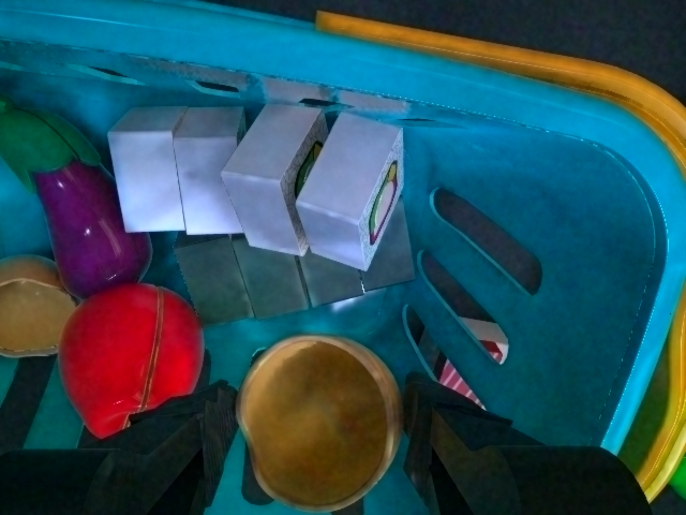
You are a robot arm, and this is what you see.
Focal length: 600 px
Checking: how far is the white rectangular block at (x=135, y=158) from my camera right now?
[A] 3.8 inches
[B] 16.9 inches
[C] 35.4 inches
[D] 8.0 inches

D

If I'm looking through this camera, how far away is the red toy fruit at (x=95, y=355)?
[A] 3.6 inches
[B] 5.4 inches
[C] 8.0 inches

C

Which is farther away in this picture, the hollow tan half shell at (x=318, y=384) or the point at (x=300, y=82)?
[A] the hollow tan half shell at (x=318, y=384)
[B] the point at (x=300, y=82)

A

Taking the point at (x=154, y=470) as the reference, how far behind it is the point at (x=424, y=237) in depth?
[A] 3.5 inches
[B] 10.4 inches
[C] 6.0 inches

C

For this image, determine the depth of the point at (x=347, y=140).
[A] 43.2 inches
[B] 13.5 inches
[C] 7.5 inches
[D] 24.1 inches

C

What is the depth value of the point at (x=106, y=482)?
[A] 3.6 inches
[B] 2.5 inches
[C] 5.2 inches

A

